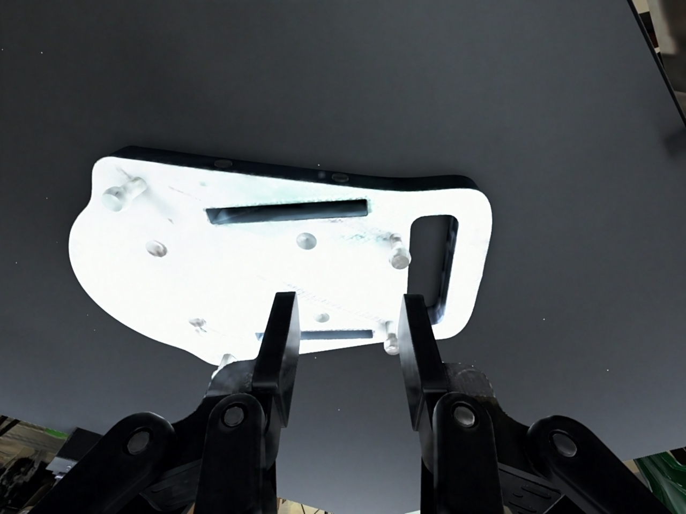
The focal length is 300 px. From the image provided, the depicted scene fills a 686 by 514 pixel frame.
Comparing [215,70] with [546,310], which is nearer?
[215,70]

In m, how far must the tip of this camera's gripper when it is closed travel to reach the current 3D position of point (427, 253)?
0.122

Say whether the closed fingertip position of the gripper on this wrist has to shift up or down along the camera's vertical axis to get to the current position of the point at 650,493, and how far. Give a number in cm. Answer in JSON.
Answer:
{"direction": "down", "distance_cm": 2.3}

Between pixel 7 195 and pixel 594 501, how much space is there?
31.5 cm

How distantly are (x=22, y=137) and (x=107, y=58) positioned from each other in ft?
0.262

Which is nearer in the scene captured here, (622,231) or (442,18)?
(442,18)

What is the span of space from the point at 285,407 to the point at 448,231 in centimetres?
15.6

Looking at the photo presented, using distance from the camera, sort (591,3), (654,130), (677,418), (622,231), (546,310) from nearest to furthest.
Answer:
(591,3) → (654,130) → (622,231) → (546,310) → (677,418)

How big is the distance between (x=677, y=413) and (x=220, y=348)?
485 millimetres

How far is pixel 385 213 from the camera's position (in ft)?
0.573

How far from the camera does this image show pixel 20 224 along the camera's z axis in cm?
21.4

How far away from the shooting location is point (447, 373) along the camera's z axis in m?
0.081

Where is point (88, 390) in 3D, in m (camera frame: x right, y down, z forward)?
(-0.294, 0.154, 0.350)

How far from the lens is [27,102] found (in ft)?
0.542

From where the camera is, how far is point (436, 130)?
16.6cm

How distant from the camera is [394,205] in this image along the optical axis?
0.563ft

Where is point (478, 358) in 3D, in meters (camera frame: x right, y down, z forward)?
(0.128, 0.096, 0.286)

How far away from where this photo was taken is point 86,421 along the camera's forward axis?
1.308ft

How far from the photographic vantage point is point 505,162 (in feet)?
0.574

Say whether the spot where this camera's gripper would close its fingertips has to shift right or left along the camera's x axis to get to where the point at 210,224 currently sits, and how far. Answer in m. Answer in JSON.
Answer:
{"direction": "left", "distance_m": 0.082}

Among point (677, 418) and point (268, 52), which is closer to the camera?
point (268, 52)

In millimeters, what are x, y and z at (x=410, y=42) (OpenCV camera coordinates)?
(32, -101, 143)

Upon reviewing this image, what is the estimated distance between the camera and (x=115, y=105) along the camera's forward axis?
164 mm

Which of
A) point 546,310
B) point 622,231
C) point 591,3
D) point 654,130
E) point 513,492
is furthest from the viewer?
point 546,310

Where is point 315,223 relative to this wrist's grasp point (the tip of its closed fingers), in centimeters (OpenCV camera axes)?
(-1.8, -4.0, 6.9)

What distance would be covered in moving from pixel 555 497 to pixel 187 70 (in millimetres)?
209

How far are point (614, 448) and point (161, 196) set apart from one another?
57.3 centimetres
